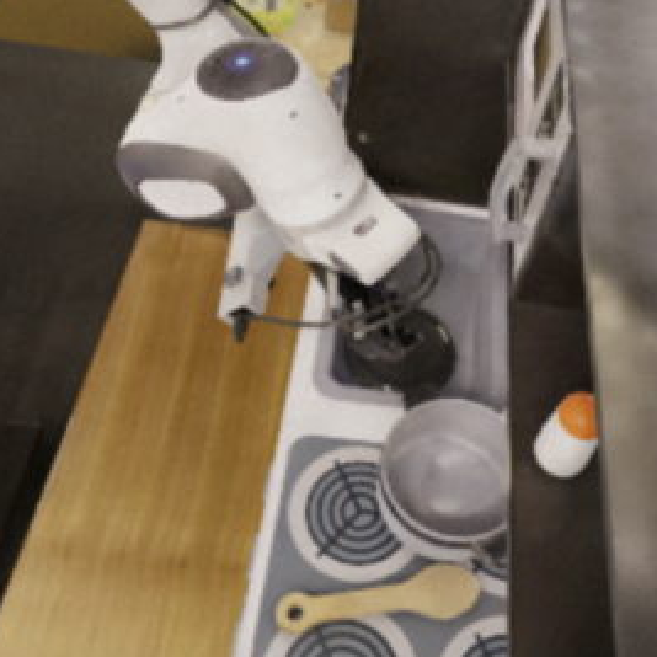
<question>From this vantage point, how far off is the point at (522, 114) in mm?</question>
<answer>Its depth is about 643 millimeters.</answer>
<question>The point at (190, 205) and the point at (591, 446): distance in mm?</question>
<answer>They're about 357 millimeters apart.</answer>
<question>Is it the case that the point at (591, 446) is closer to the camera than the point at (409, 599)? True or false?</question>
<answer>true</answer>
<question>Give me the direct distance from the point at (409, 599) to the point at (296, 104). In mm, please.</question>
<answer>Approximately 386 millimeters.</answer>
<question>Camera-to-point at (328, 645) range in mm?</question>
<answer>The depth is 638 millimeters.</answer>
